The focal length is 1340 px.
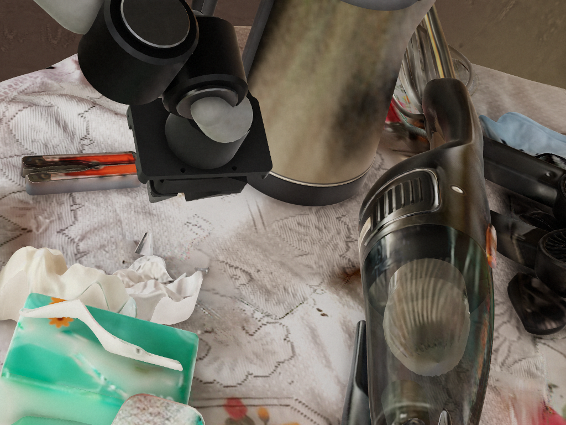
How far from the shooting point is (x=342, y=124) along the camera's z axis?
3.832ft

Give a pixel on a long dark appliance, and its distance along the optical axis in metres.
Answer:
[452, 199], 1.108 metres

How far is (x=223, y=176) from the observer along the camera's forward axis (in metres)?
0.994

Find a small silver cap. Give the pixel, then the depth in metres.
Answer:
(143,246), 1.121 metres

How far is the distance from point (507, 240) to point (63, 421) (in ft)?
1.560

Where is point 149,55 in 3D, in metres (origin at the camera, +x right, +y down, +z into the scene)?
(-0.082, -0.097, 0.821)

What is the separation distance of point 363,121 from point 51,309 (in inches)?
13.98

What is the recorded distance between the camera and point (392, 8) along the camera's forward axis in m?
1.101

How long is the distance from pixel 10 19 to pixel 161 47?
1.978m

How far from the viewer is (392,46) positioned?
113.6cm

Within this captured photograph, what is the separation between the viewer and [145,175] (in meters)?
0.968

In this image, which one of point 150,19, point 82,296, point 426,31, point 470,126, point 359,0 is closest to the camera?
point 150,19

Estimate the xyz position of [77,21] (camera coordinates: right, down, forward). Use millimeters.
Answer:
(-129, -120, 840)

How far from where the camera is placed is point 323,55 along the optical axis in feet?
3.687

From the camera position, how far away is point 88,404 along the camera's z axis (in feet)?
3.074

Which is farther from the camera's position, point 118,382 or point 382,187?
point 382,187

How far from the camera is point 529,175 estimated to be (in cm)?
129.2

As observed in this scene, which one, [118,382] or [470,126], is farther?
[470,126]

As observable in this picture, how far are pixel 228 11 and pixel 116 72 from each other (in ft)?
6.957
